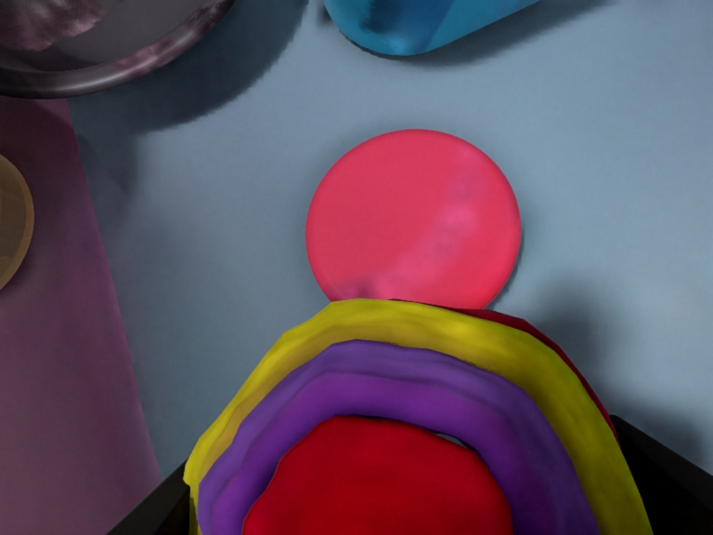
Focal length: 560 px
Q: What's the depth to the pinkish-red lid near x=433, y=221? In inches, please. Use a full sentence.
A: Relative to the camera, the pinkish-red lid near x=433, y=221 sits at a depth of 7.1 inches.
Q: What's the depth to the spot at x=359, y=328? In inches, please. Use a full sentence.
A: Relative to the camera, the spot at x=359, y=328 sits at a depth of 3.2 inches.
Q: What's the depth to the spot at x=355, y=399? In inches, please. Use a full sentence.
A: Relative to the camera, the spot at x=355, y=399 sits at a depth of 2.7 inches.
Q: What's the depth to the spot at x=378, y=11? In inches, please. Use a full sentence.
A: Relative to the camera, the spot at x=378, y=11 sits at a depth of 7.6 inches.
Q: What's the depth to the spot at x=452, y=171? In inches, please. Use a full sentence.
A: Relative to the camera, the spot at x=452, y=171 sits at a depth of 7.2 inches.
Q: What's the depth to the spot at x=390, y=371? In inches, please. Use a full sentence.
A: Relative to the camera, the spot at x=390, y=371 sits at a depth of 2.8 inches.
